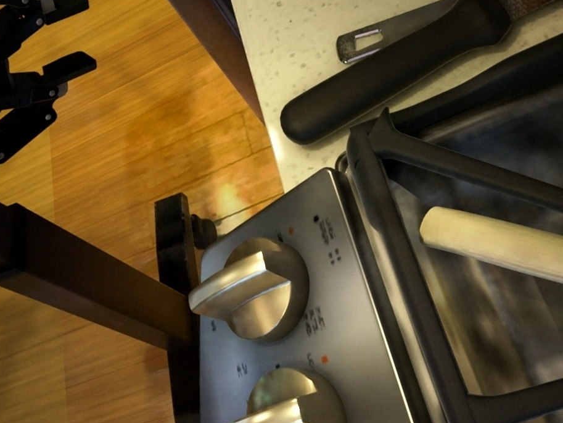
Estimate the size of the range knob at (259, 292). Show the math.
Real size ≈ 5.3 cm
Endpoints: (228, 324), (300, 253)
Apparent size = √((300 − 228)² + (324 − 253)²) = 101 px
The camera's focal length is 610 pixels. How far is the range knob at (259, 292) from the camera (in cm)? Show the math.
Depth = focal length × real size / apparent size = 610 × 5.3 / 101 = 32.0 cm
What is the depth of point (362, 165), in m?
0.291
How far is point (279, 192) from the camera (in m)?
1.440
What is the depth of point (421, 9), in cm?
36.0
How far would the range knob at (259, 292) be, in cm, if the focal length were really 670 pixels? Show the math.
Depth = focal length × real size / apparent size = 670 × 5.3 / 101 = 35.2 cm
